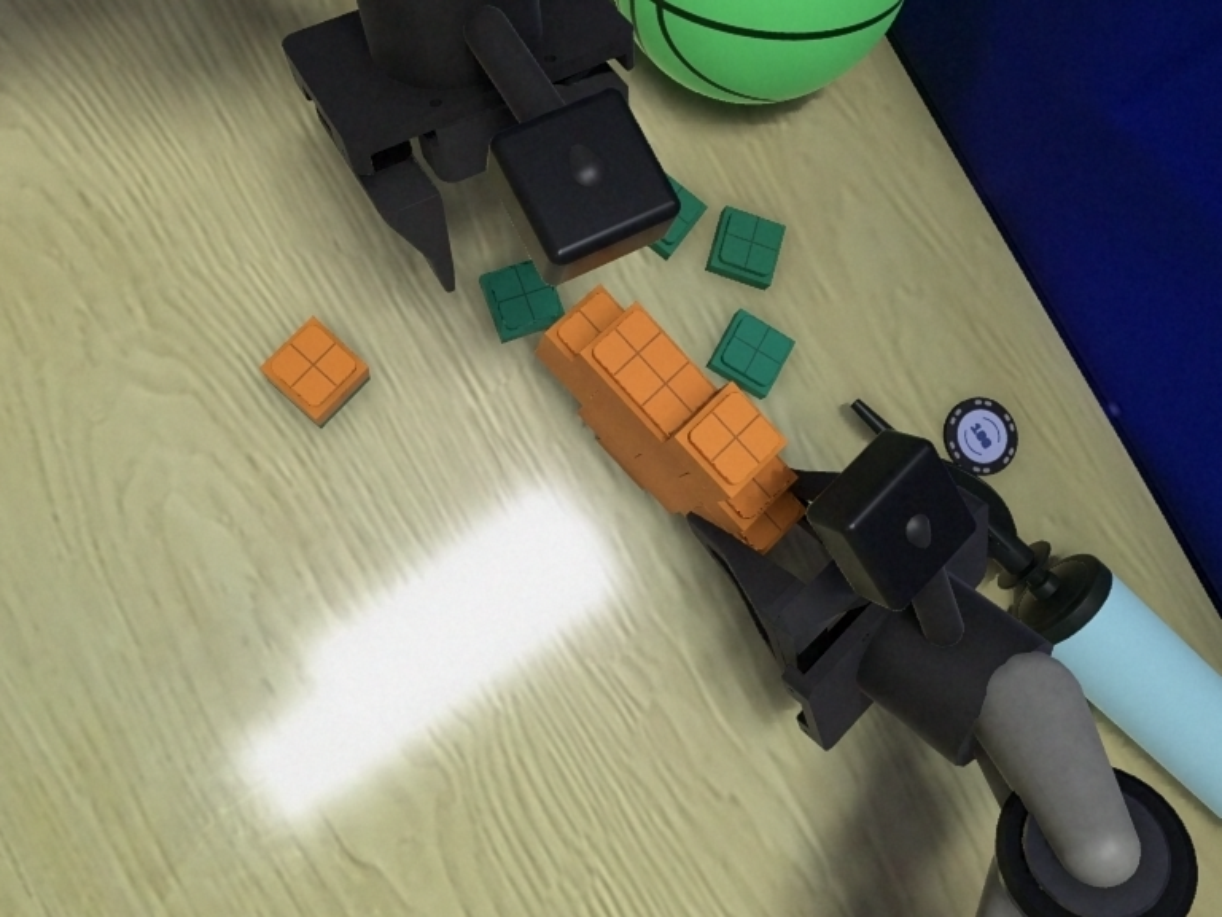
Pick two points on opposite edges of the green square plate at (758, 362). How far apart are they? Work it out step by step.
Physical size ≈ 3.2 cm
Edge pixels: (721, 337), (780, 370)
Apparent size = √((780 - 721)² + (370 - 337)²) = 68 px
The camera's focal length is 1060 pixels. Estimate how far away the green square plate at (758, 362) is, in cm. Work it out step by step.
Depth = focal length × physical size / apparent size = 1060 × 3.2 / 68 = 49.9 cm
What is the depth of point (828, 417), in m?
0.524
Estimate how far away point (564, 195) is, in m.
0.290
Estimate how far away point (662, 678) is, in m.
0.494
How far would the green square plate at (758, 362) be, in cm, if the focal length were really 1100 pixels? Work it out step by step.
Depth = focal length × physical size / apparent size = 1100 × 3.2 / 68 = 51.8 cm
